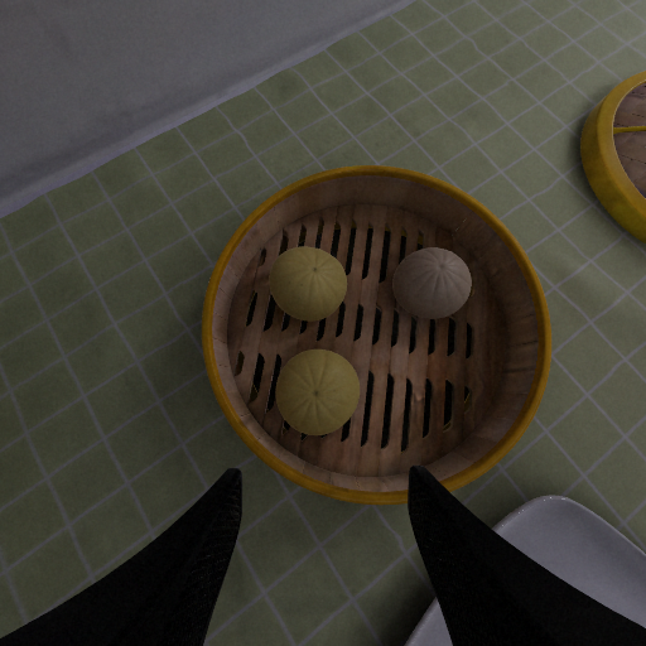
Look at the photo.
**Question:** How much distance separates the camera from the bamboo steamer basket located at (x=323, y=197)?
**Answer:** 218 mm.

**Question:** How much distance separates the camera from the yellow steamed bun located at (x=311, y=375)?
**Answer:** 166 mm.

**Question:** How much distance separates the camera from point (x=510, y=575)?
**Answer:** 61 mm.

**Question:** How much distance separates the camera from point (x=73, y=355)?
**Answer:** 230 mm.

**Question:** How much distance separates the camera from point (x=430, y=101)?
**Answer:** 291 mm.

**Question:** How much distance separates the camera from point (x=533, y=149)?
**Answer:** 279 mm.

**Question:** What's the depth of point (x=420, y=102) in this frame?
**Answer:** 290 mm.

